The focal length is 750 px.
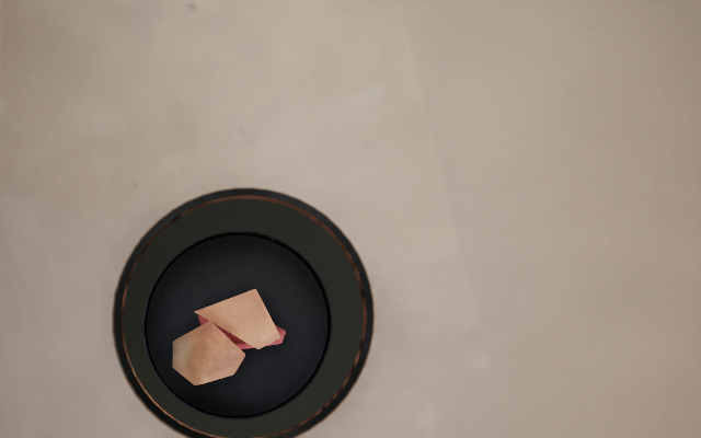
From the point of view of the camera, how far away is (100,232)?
1.046 feet

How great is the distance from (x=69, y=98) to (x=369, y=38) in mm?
138

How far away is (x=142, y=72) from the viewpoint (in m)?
0.333

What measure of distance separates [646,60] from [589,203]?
0.082m

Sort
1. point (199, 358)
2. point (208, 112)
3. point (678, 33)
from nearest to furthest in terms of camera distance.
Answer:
1. point (199, 358)
2. point (208, 112)
3. point (678, 33)

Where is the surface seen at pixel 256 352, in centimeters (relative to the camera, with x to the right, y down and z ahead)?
(-4.0, 5.7, 31.9)

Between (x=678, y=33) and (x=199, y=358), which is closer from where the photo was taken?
(x=199, y=358)

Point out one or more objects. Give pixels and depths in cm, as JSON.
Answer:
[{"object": "light orange paper scrap", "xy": [202, 354], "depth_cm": 30.7}, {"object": "peach paper scrap", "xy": [256, 327], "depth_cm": 31.4}]

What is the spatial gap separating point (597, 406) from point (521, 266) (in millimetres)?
72

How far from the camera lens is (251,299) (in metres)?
0.315

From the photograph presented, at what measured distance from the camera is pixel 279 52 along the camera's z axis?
346mm

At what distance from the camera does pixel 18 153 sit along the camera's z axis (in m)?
0.318

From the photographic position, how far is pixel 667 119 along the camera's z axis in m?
0.375

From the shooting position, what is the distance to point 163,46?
1.106 ft

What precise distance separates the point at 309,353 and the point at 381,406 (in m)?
0.040

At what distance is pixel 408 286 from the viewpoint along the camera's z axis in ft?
1.109

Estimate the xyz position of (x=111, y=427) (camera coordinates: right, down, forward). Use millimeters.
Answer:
(-98, 85, 307)

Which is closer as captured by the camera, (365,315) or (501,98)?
(365,315)
